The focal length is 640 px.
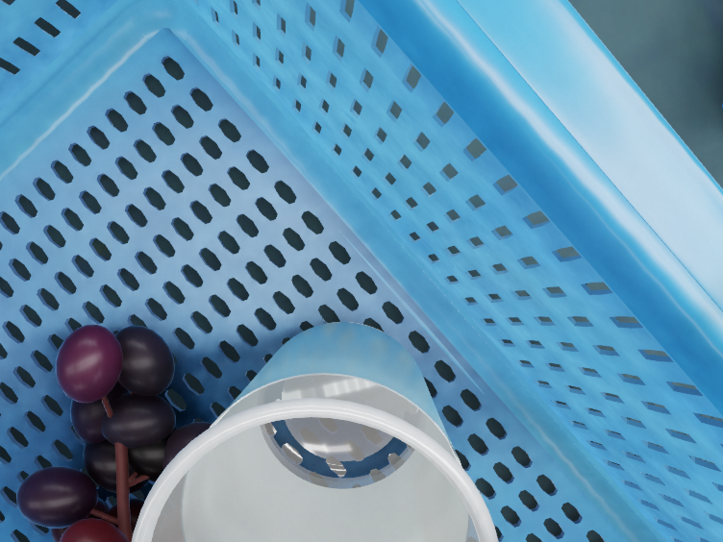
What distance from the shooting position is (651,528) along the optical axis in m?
0.183

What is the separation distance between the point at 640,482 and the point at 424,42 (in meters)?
0.131

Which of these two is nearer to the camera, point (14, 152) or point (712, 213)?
point (712, 213)

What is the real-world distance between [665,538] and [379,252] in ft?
0.389

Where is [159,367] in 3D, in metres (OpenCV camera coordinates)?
(-0.056, 0.027, 0.177)

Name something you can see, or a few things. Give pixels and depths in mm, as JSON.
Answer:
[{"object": "dark red grapes", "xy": [130, 426], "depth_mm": 174}]

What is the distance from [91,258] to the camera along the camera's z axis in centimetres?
19.0

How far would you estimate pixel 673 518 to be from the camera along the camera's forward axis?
163 millimetres

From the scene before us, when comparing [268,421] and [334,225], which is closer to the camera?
[268,421]

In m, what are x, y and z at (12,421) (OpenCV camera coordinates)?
(-0.107, 0.046, 0.194)

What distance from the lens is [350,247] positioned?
18.9cm

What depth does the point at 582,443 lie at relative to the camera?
0.180m

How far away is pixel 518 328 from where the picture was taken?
0.507 feet

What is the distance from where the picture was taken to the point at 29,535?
7.71 inches

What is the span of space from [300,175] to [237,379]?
0.064 metres

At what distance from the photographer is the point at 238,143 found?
0.188 metres

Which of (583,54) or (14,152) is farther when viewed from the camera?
(14,152)

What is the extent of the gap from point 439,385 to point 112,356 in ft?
0.305
